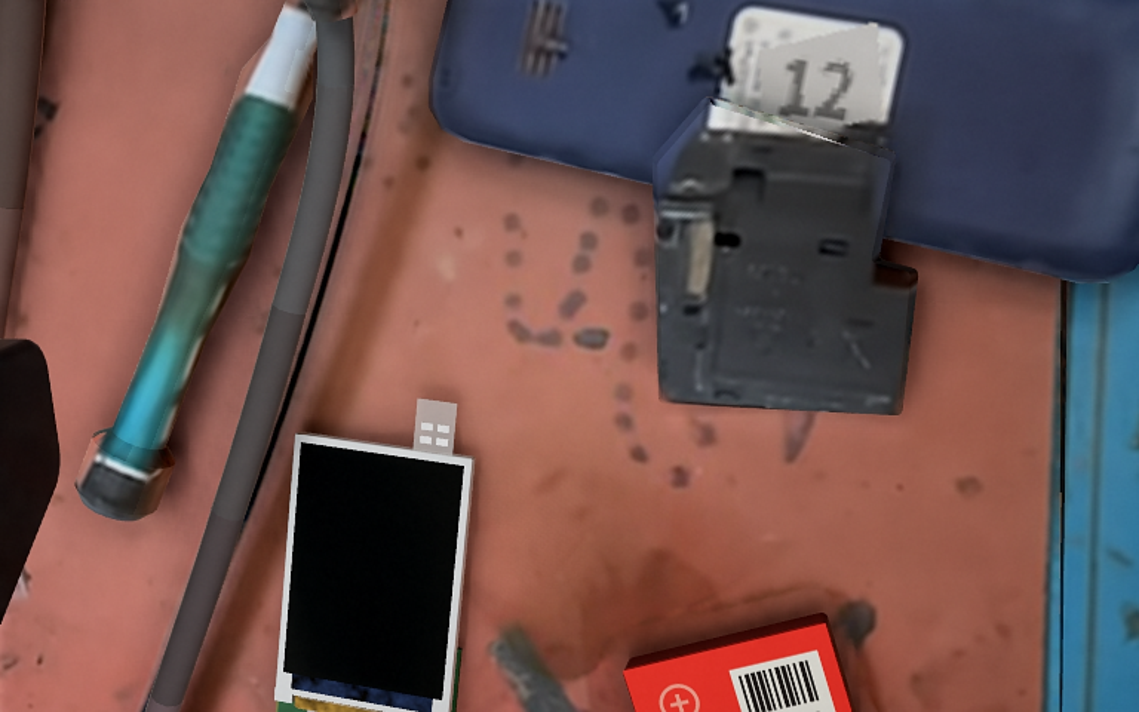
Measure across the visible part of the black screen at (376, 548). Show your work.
True size ≈ 4.7 cm
Endpoints: (364, 707), (385, 443)
Size in the image = √((385 - 364)² + (707 - 443)²) = 265 px
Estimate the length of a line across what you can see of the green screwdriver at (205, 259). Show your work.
True size ≈ 1.1 cm
Endpoints: (175, 247), (240, 273)
Size in the image = √((240 - 175)² + (273 - 247)²) = 70 px
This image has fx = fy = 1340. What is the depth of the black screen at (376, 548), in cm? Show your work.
Distance from the camera = focal length · true size / size in the image = 1340 · 4.7 / 265 = 23.8 cm
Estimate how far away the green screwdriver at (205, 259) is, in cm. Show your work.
Distance from the camera = focal length · true size / size in the image = 1340 · 1.1 / 70 = 21.1 cm
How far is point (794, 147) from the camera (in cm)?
20.4
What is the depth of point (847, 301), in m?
0.209
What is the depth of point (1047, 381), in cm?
21.1
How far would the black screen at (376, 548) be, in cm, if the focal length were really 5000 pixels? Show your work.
Distance from the camera = focal length · true size / size in the image = 5000 · 4.7 / 265 = 88.7 cm
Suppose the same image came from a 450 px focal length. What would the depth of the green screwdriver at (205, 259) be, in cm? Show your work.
Distance from the camera = focal length · true size / size in the image = 450 · 1.1 / 70 = 7.1 cm
